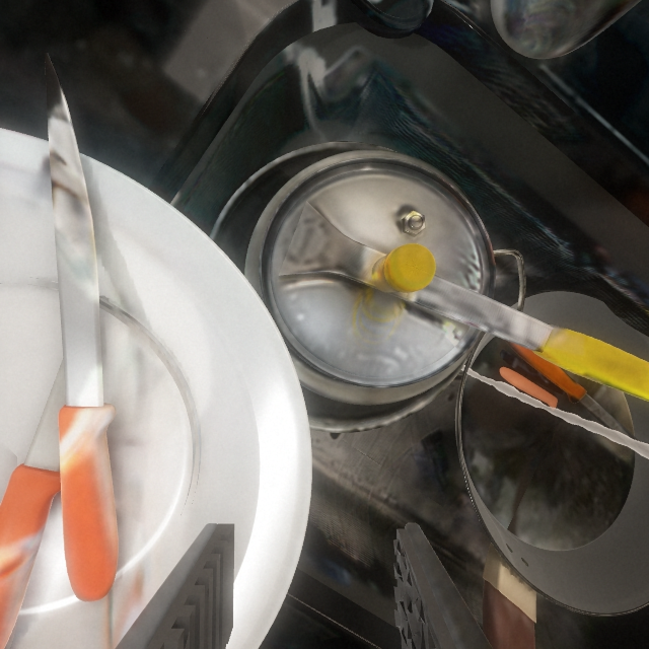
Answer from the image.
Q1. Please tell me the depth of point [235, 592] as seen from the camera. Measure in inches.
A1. 4.6 inches

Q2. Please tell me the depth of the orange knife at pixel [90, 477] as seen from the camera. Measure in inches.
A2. 4.4 inches

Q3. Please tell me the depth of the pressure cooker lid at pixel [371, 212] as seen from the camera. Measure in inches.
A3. 7.0 inches

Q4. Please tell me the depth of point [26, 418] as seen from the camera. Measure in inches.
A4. 4.9 inches

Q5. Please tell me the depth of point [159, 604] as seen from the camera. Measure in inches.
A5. 2.0 inches

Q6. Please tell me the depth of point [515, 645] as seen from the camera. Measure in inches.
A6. 8.0 inches

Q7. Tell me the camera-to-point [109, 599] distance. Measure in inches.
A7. 5.1 inches

